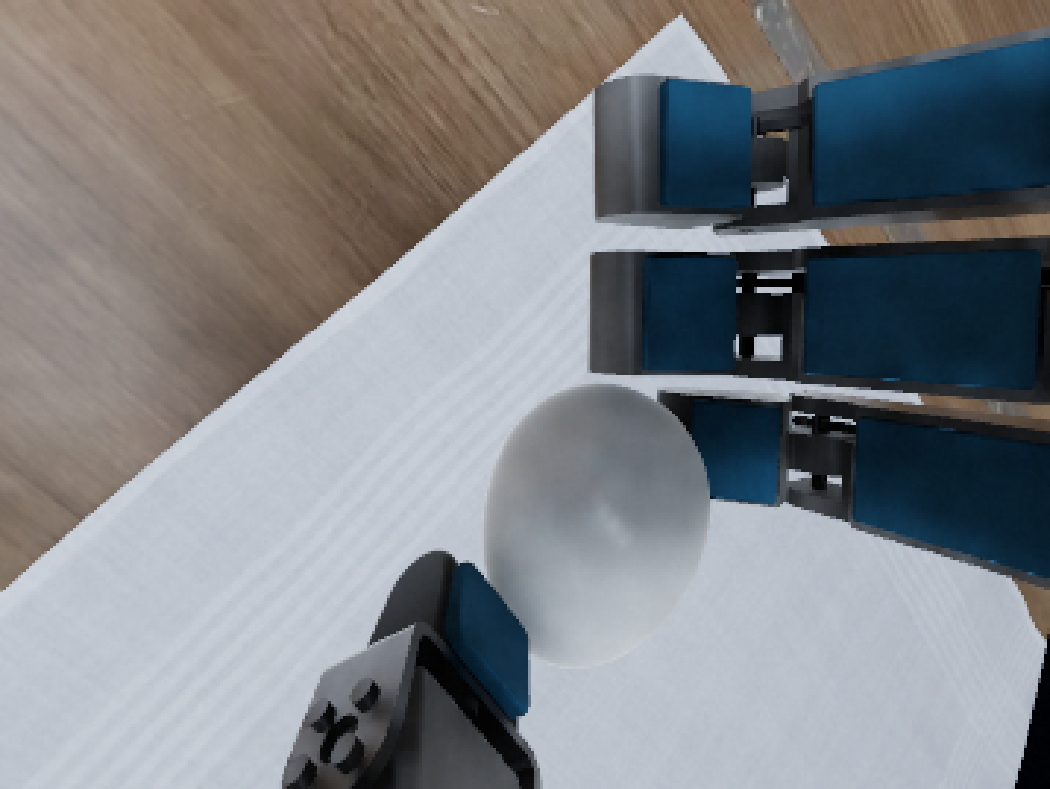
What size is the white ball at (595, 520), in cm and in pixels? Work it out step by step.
True size ≈ 5.4 cm
Opposite edges: (595, 384), (595, 665)
Size in the image = 665 − 384 = 281 px
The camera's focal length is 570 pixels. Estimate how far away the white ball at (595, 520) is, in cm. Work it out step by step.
Depth = focal length × true size / size in the image = 570 × 5.4 / 281 = 11.0 cm
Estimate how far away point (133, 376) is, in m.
0.137
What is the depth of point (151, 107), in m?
0.138
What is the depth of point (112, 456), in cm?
13.5
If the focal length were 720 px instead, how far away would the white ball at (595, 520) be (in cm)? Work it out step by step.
Depth = focal length × true size / size in the image = 720 × 5.4 / 281 = 13.8 cm
